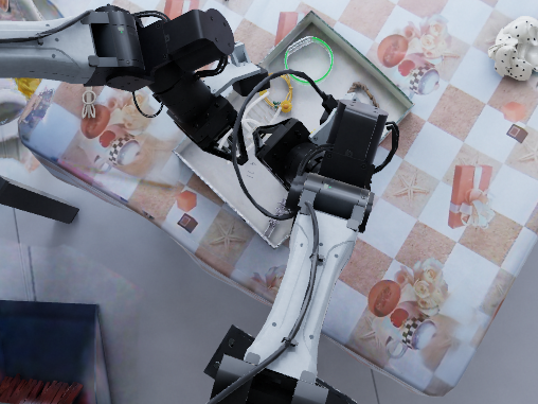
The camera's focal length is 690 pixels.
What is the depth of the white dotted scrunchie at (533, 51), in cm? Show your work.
True size ≈ 8.2 cm
Edge pixels: (511, 22), (536, 72)
Size in the image = √((536 − 511)² + (72 − 22)²) = 56 px
Depth = focal length × true size ÷ size in the image = 690 × 8.2 ÷ 56 = 101.0 cm
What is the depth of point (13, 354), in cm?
158.7
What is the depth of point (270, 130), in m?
0.90
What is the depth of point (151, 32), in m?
0.80
